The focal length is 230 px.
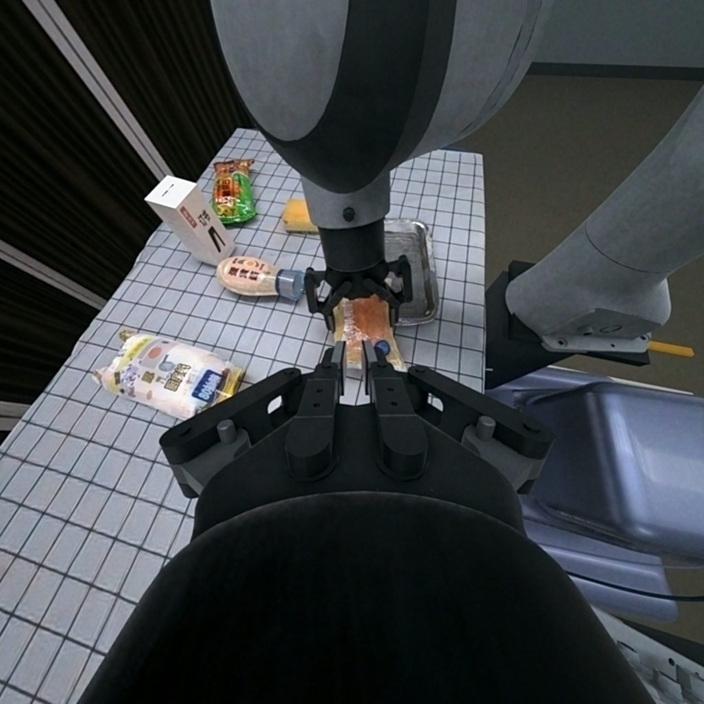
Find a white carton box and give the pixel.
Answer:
(204, 229)

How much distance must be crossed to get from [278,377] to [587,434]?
458mm

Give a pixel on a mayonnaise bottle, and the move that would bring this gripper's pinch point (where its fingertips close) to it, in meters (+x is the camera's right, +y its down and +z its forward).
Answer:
(255, 282), offset (-0.171, -0.125, 0.241)

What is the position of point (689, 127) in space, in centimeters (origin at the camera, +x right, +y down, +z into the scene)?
(29.1, -19.4, 19.5)

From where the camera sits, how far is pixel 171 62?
0.627 metres

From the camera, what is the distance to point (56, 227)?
70.9 cm

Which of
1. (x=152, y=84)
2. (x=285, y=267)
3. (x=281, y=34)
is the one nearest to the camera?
(x=281, y=34)

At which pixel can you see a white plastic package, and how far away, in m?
[154,373], 0.316 m

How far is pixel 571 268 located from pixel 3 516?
843 mm

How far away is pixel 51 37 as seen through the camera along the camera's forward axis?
0.500 meters

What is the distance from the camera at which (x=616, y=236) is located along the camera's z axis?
25.1 centimetres

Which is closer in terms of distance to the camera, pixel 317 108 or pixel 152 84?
pixel 317 108

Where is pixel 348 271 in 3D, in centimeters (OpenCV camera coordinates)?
(-0.4, -10.1, 28.4)

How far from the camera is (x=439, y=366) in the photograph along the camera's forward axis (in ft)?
1.230

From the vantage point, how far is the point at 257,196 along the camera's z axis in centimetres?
55.3

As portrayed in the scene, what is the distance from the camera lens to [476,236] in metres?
0.483

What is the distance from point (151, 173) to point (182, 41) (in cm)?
35.3

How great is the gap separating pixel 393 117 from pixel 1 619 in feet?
2.036

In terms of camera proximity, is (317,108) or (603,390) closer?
(317,108)

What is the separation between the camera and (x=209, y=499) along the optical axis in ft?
0.181
